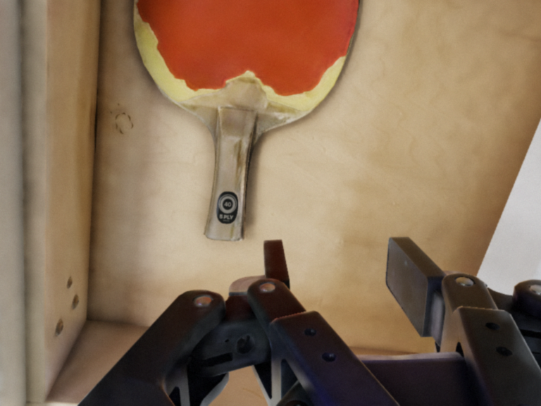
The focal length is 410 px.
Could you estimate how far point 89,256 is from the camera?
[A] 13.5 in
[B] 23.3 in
A
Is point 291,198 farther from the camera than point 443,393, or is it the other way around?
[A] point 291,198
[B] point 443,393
A
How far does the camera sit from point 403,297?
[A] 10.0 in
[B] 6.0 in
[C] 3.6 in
B
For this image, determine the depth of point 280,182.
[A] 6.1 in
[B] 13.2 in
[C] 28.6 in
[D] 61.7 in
B
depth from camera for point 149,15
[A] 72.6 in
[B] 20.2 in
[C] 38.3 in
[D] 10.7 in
D
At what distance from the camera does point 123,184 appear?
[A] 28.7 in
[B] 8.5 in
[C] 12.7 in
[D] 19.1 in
C
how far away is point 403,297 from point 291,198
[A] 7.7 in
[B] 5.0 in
A
